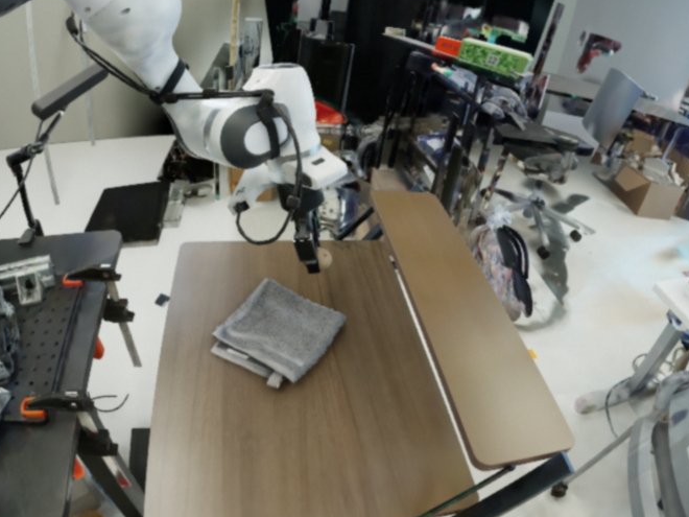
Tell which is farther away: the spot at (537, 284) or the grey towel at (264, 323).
the spot at (537, 284)
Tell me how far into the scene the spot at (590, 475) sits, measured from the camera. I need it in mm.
1310 mm
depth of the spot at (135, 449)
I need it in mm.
1165 mm
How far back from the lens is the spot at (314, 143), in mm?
669 mm
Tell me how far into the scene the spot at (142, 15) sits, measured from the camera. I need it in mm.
414 mm
